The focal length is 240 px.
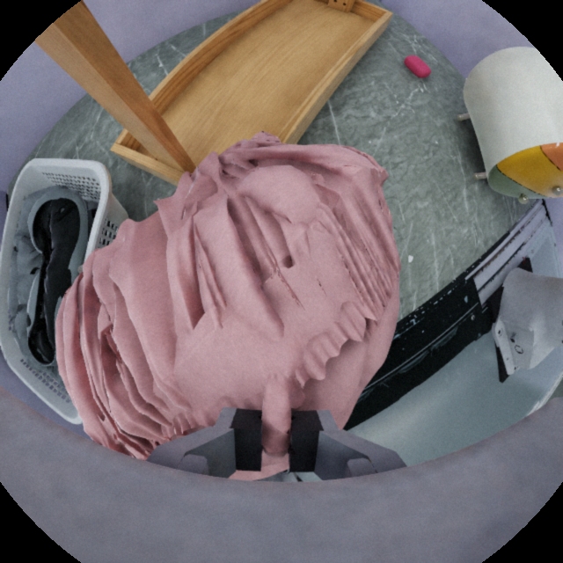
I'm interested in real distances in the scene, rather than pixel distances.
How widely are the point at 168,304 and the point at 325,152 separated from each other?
12.6 centimetres

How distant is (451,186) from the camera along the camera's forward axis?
29.9 cm

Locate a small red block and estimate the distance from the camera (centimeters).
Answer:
(420,67), 26.0 centimeters

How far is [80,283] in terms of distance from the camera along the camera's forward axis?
0.596 feet

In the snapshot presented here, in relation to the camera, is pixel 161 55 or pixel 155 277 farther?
pixel 161 55

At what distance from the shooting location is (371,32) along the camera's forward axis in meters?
0.23

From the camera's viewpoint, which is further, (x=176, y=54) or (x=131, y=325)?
(x=176, y=54)

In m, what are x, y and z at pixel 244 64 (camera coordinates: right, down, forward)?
(-0.062, -0.357, 0.274)

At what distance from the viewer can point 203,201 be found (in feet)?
0.57

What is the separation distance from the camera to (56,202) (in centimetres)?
19.9

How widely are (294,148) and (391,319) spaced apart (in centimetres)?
12.3

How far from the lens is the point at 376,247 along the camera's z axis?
0.336 ft

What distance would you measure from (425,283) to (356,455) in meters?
0.33

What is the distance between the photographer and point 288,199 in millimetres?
113

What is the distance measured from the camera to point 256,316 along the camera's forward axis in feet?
0.29

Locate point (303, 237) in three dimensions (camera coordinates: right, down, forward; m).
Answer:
(0.009, -0.019, 0.102)

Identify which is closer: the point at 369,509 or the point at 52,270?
the point at 369,509

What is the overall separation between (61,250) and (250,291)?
28.8cm
